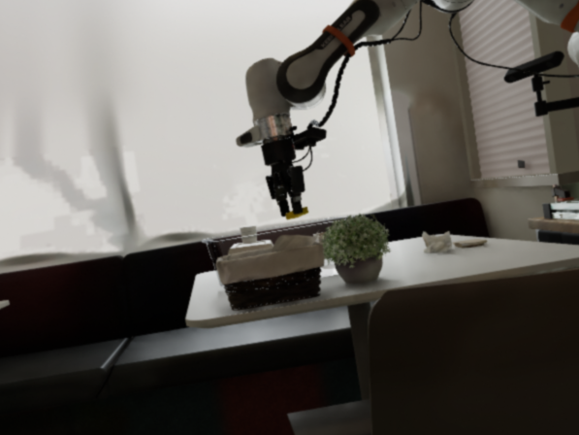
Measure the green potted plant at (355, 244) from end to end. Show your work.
Real size ≈ 12.0 cm
Edges: (340, 275), (369, 218)
Apparent size = √((369 − 340)² + (275 − 218)²) = 64 px
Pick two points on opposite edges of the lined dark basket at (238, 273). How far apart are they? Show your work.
Real size ≈ 17.2 cm
Edges: (222, 284), (320, 267)
Apparent size = √((320 − 222)² + (284 − 267)²) = 99 px
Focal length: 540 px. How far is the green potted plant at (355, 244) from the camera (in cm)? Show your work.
Distance from the camera = focal length × real size / apparent size = 540 × 12.0 / 64 = 101.2 cm
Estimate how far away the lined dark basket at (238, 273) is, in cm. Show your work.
Distance from the camera = focal length × real size / apparent size = 540 × 17.2 / 99 = 93.8 cm
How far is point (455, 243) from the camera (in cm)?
129.0
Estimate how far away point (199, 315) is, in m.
0.946
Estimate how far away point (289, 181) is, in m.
1.227
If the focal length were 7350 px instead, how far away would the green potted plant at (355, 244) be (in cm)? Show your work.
Distance from the camera = focal length × real size / apparent size = 7350 × 12.0 / 64 = 1378.1 cm
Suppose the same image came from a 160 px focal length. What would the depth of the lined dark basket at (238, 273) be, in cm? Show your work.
Distance from the camera = focal length × real size / apparent size = 160 × 17.2 / 99 = 27.8 cm
